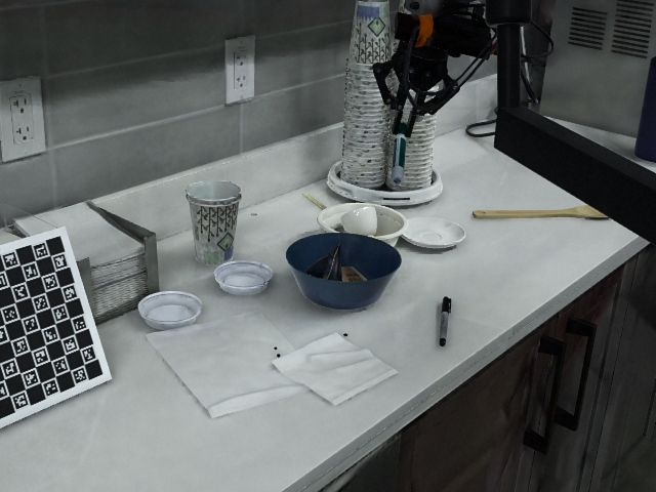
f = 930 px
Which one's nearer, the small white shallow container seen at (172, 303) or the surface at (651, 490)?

Pretty sure it's the small white shallow container seen at (172, 303).

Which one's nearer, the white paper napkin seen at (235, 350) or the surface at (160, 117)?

Pretty sure it's the white paper napkin seen at (235, 350).

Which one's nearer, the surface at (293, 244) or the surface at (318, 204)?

Pretty sure it's the surface at (293, 244).

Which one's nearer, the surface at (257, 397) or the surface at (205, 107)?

Pretty sure it's the surface at (257, 397).

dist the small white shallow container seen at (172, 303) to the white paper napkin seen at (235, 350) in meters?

~0.16 metres

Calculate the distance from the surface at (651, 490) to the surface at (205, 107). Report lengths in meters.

About 1.56 metres, straight-line.

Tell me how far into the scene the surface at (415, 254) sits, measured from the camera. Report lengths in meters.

Estimated at 1.59 metres.

